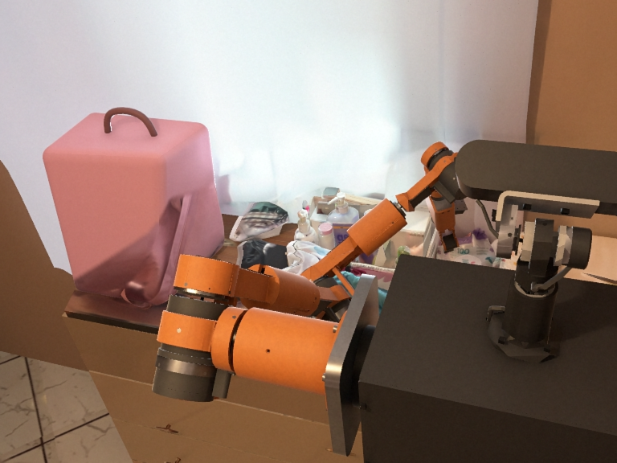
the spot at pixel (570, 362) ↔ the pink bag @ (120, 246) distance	114.6 centimetres.
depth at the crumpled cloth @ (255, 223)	167.3 centimetres.
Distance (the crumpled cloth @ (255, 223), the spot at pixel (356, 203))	26.7 centimetres.
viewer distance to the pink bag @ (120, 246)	150.3 centimetres.
